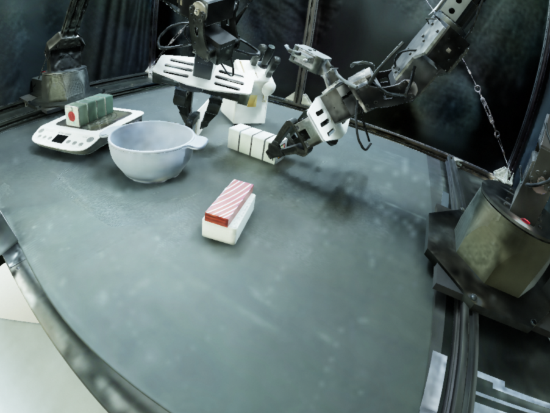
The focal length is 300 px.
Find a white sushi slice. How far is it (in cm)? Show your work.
Location: (261, 140)
Edges: (253, 157), (265, 131)
Size in the image = √((265 − 253)² + (157 − 131)²) = 29 px
Actual size ≈ 4.8 cm
Distance = focal length × actual size / size in the image = 300 × 4.8 / 29 = 49.7 cm
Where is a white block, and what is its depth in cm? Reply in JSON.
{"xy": [235, 228], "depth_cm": 28.4}
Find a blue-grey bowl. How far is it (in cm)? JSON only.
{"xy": [147, 140], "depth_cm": 43.9}
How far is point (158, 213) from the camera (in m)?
0.327
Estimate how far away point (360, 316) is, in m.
0.228
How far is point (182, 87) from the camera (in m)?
0.402
